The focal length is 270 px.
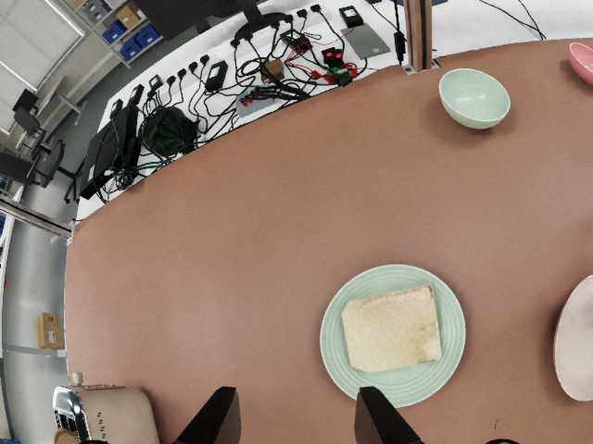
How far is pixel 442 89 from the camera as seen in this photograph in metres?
0.403

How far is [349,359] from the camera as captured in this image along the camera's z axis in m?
0.334

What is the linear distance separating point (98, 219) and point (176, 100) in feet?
1.484

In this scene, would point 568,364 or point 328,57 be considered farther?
point 328,57

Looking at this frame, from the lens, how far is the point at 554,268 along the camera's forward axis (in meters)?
0.281

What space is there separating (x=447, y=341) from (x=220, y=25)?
1.263 meters

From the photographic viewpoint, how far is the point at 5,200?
18.96 inches

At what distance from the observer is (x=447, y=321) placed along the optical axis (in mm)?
314

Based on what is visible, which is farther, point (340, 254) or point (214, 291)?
point (214, 291)

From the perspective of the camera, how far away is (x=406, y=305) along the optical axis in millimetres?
328

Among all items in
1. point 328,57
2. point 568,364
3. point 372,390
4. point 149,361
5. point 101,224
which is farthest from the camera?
point 101,224

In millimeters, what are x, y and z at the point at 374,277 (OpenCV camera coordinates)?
(110, 77, 365)

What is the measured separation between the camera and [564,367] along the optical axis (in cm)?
21.9

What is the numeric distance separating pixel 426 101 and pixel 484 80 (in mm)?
128

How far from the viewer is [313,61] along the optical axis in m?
0.602

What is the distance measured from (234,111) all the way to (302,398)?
62.4 cm

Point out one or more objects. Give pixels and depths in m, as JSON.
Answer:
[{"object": "green bowl", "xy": [481, 101], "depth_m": 0.399}, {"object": "bread slice", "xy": [408, 334], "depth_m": 0.316}]

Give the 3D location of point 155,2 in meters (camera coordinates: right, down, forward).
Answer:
(-0.440, -0.684, 0.566)
